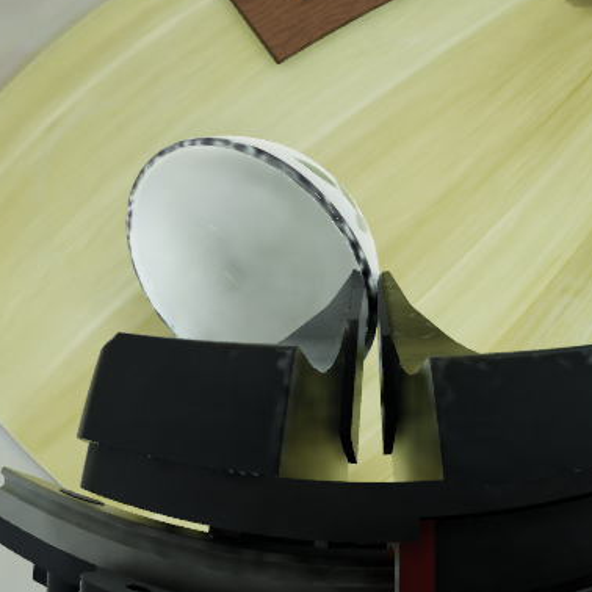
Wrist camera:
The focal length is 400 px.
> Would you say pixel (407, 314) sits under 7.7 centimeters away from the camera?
No.
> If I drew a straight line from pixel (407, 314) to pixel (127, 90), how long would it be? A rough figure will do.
Approximately 24 centimeters.
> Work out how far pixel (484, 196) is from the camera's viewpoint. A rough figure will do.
Approximately 28 centimeters.
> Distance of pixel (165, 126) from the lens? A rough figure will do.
Approximately 24 centimeters.
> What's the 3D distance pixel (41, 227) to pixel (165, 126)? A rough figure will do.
Approximately 11 centimeters.
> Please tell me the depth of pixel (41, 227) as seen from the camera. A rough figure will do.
Approximately 24 centimeters.
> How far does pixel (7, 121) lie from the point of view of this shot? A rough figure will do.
Approximately 22 centimeters.
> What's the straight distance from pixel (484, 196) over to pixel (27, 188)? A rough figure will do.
Approximately 34 centimeters.
